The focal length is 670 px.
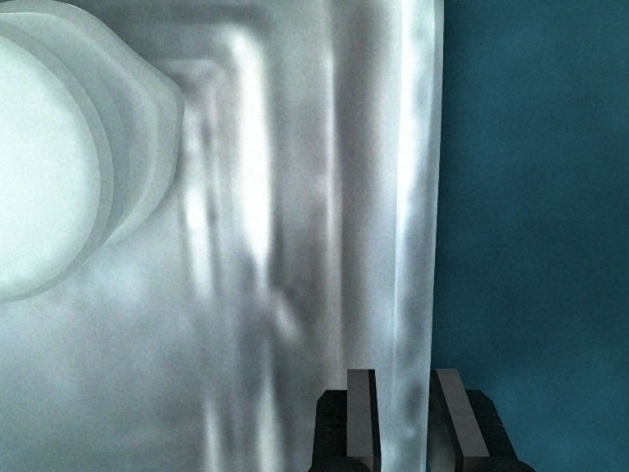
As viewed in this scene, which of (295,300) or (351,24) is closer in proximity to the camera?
(351,24)

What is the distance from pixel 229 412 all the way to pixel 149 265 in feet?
0.151

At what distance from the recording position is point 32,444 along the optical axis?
187 mm

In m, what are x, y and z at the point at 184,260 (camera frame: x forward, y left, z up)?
(0.170, 0.033, -0.006)

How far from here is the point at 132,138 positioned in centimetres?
13.2

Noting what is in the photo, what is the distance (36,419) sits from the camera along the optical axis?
0.607 ft

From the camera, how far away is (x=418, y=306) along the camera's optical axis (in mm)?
153

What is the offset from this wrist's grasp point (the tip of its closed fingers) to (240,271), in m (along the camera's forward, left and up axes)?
(0.011, 0.040, 0.035)

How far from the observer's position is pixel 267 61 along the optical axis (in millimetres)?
155

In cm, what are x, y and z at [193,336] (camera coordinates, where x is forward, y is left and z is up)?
(17.6, 3.1, -2.6)

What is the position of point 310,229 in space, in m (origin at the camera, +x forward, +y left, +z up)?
(0.166, 0.001, 0.002)

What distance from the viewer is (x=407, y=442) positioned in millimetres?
164

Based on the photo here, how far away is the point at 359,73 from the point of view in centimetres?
15.0

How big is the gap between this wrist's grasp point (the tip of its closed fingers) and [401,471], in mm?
17

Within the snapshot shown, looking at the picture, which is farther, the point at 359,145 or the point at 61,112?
the point at 359,145

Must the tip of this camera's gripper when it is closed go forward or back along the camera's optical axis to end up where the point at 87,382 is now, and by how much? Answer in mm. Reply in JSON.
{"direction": "forward", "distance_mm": 22}

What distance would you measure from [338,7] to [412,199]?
4.6 centimetres

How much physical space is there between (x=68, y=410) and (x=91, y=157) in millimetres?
95

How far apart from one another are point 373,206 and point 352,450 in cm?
5.4

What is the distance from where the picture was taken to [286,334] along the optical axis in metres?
0.175

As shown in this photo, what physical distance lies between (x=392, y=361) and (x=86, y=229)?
76 millimetres

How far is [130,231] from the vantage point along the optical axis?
0.159 metres

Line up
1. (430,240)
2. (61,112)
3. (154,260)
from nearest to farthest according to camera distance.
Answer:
(61,112) < (430,240) < (154,260)

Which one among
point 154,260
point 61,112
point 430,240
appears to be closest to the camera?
point 61,112

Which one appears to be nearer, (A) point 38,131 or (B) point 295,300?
(A) point 38,131
